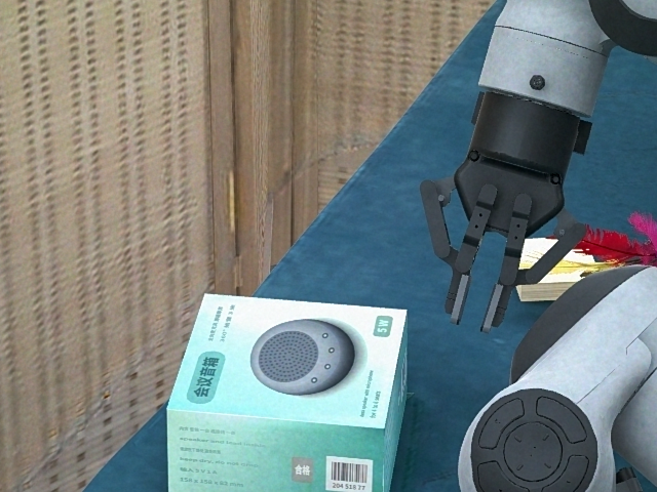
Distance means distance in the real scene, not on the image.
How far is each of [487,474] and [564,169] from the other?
0.54 metres

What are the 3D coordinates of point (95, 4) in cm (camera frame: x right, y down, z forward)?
(-24.9, -25.9, 264.6)

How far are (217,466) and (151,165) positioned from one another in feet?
3.28

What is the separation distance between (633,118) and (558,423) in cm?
112.4

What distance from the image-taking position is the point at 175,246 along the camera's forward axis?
2.88m

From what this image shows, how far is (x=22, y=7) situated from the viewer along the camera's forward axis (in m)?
2.57

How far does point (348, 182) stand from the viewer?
2.29 meters

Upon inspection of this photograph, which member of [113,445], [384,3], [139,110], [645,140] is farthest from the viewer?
[384,3]

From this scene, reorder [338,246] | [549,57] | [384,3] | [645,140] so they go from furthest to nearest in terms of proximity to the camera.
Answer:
[384,3]
[645,140]
[338,246]
[549,57]

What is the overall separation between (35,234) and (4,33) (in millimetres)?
255

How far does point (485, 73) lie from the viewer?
182.8 cm

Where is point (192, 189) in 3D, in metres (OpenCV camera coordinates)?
(-0.158, -0.066, 2.867)

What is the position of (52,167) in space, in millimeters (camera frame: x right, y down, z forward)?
(-301, -86, 2695)

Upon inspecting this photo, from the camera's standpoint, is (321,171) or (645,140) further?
(321,171)

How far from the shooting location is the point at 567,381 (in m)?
1.33

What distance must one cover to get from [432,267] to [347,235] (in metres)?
0.09

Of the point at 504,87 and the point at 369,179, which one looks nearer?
the point at 504,87

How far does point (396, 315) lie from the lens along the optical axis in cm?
194.0

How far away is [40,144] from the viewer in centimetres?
266.8

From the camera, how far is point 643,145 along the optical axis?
2361 millimetres

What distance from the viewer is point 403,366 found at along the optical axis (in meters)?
1.95

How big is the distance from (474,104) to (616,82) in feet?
0.50

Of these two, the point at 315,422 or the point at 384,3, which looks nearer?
the point at 315,422
